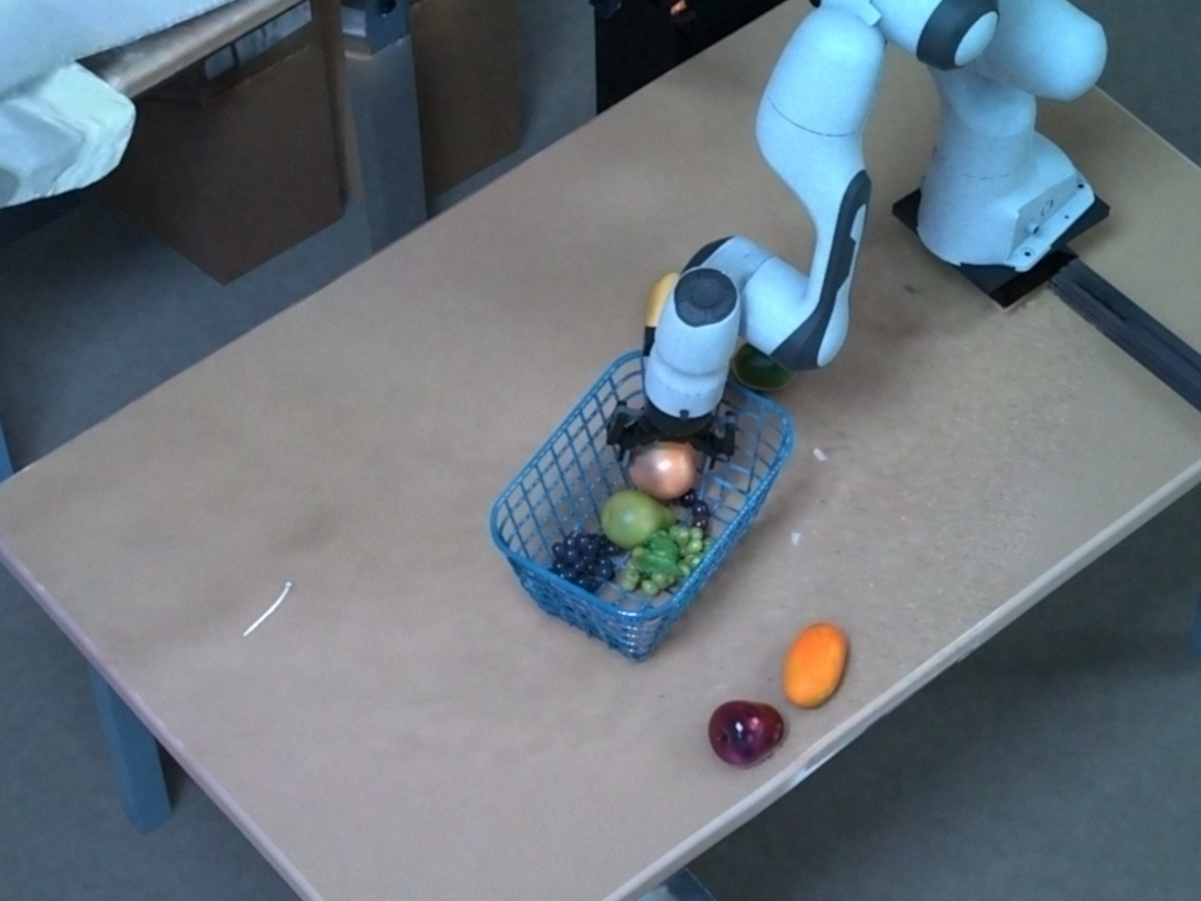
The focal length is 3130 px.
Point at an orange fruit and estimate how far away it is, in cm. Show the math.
Location: (817, 673)
Opposite edges: (788, 656), (840, 673)
Size in pixels = √((840 - 788)² + (673 - 656)²) = 55 px
True size ≈ 6.1 cm
Depth = focal length · true size / size in pixels = 3130 · 6.1 / 55 = 347.1 cm
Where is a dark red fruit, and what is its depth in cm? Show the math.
Location: (730, 727)
Opposite edges: (707, 733), (785, 733)
Size in pixels = 785 - 707 = 78 px
True size ≈ 8.6 cm
Depth = focal length · true size / size in pixels = 3130 · 8.6 / 78 = 345.1 cm
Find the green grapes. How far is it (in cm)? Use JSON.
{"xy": [655, 562], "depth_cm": 357.1}
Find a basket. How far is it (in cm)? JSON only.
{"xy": [709, 564], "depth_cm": 349.0}
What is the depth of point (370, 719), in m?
3.521
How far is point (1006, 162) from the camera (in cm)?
366.0
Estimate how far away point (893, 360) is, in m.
3.820
